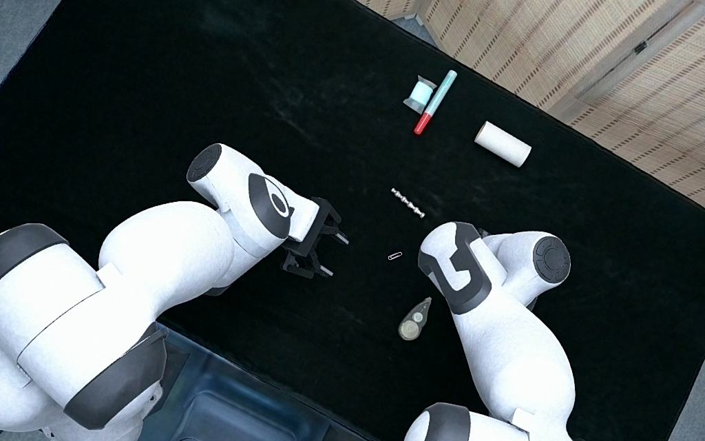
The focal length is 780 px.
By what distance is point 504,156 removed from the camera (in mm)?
1507

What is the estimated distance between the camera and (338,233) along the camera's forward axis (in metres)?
1.351

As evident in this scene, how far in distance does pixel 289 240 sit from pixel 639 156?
112.8cm

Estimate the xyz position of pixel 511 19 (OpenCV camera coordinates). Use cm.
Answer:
(38.1, -48.0, 187.3)

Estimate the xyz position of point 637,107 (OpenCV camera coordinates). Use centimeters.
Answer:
(63.0, -25.1, 173.5)

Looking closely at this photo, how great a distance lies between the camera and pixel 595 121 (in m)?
1.869

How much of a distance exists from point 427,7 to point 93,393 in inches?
69.51

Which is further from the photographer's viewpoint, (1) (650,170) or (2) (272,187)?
(1) (650,170)

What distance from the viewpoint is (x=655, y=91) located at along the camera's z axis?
164.6cm

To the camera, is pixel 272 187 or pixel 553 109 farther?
pixel 553 109

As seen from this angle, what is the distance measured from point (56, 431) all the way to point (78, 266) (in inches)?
14.31

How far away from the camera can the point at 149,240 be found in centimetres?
76.9

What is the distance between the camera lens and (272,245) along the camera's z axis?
3.625ft

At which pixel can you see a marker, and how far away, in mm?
(446, 85), 1530 mm

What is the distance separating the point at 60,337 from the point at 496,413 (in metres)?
0.447

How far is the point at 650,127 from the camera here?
1805mm

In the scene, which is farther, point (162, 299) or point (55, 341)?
point (162, 299)

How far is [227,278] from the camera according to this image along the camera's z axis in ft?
3.661

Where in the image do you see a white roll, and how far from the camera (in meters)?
(513, 145), 1.495 meters
